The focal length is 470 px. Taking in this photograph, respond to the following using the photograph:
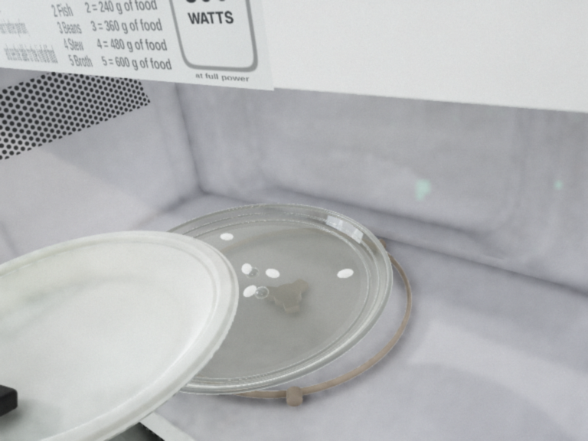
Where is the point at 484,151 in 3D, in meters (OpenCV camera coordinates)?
(0.147, -0.053, 0.365)

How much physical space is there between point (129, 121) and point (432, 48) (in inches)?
17.32

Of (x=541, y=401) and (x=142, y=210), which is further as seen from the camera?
(x=142, y=210)

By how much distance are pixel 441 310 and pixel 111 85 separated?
0.361 meters

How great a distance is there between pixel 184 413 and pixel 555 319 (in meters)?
0.259

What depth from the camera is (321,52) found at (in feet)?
0.339

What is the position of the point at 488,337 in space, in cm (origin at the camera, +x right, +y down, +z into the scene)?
(13.3, 8.0, 32.3)

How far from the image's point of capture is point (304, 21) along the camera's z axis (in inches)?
4.02

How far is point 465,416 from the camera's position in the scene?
273 mm

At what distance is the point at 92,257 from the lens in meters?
0.264

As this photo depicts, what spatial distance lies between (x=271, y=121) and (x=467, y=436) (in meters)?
0.334

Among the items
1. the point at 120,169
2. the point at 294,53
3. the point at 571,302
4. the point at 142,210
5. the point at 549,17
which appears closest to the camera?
the point at 549,17

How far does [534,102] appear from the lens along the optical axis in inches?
3.26

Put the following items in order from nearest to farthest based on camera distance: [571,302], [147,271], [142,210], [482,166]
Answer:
[147,271] < [571,302] < [482,166] < [142,210]

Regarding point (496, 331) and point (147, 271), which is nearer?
point (147, 271)

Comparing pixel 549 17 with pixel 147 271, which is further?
pixel 147 271

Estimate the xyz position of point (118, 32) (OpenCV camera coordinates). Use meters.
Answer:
(-0.053, -0.056, 0.141)

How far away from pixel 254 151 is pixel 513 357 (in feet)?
1.065

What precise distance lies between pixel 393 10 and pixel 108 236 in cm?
22.3

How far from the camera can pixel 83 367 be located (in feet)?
0.655

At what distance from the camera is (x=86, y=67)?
16.0 centimetres

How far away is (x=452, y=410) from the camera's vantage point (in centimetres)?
27.7

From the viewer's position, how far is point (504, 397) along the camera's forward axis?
0.281 m
